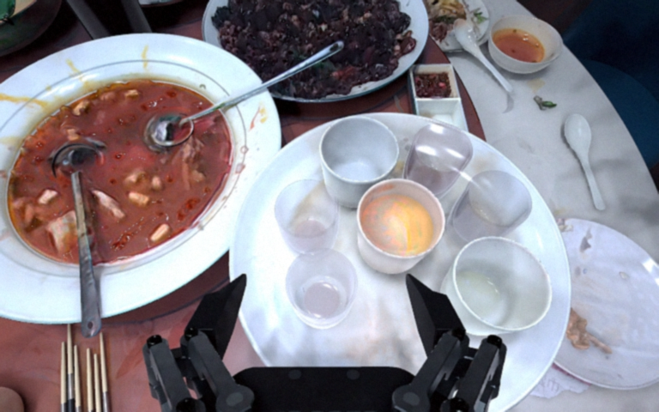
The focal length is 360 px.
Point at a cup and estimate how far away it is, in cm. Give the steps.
Position in the image: (394, 242)
Endpoints: (400, 178), (400, 272)
Size in pixels = 272 - 178 = 94 px
True size ≈ 8.4 cm
Depth = focal length · true size / size in pixels = 360 · 8.4 / 94 = 32.2 cm
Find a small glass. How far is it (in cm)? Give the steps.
Position in the image: (507, 196)
Endpoints: (451, 239), (519, 181)
Size in pixels = √((519 - 451)² + (239 - 181)²) = 89 px
True size ≈ 8.0 cm
Depth = focal length · true size / size in pixels = 360 · 8.0 / 89 = 32.4 cm
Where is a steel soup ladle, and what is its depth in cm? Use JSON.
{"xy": [87, 326], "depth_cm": 31.5}
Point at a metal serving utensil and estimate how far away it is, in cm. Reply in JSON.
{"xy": [325, 53], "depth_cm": 43.7}
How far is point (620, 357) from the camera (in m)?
0.423
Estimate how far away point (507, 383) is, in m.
0.285
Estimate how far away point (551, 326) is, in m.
0.301
